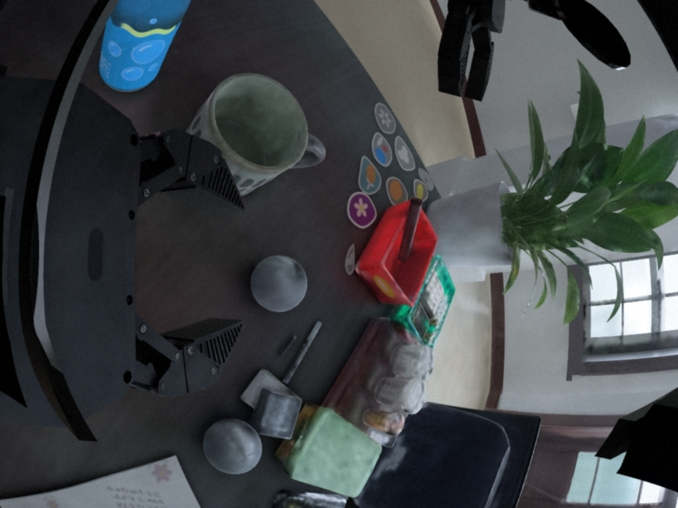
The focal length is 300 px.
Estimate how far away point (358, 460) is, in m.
0.32
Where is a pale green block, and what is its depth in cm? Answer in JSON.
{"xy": [331, 446], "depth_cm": 29.2}
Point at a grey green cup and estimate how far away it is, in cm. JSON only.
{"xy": [279, 141], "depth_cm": 28.4}
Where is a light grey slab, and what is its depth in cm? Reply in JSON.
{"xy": [259, 380], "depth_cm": 27.8}
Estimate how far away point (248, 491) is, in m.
0.25
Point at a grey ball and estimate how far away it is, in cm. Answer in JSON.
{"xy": [286, 282], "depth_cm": 26.6}
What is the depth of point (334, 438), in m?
0.30
